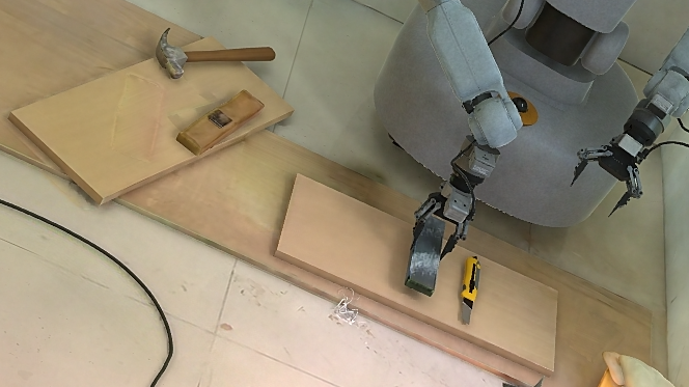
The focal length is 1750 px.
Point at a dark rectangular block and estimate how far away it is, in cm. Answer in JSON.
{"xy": [423, 276], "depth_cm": 337.0}
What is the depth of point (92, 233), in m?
3.13
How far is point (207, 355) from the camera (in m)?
3.05
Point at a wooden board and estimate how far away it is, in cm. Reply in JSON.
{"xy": [100, 143], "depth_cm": 327.4}
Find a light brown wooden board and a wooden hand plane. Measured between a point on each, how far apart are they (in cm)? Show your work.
Light brown wooden board: at (370, 269), depth ≈ 338.6 cm
Wooden hand plane: at (240, 112), depth ≈ 351.1 cm
Gap across the image ≈ 41.0 cm
Depth gap = 351.1 - 338.6 = 12.5 cm
Distance = √(gap across the image² + depth gap²) = √(41.0² + 12.5²) = 42.9 cm
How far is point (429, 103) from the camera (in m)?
3.56
